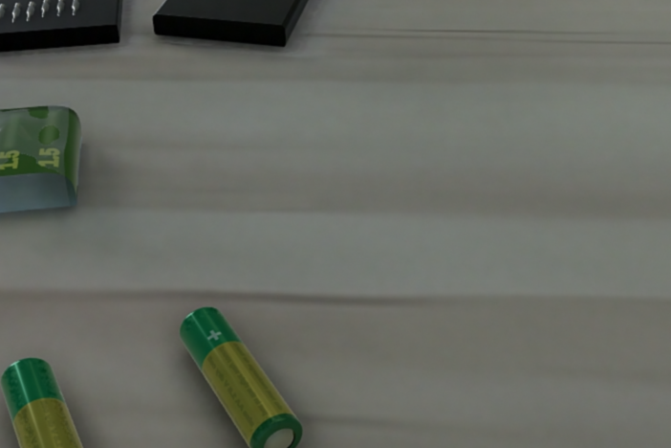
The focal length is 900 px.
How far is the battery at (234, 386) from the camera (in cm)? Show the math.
Actual span ≈ 1.3 cm
Edge pixels: (219, 398), (260, 368)
Span in the image = √((260 - 219)² + (398 - 368)²) = 51 px
Depth = focal length · actual span / span in the image = 900 · 1.3 / 51 = 22.9 cm
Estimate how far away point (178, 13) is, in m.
0.416
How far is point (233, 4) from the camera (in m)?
0.424
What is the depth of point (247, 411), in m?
0.220
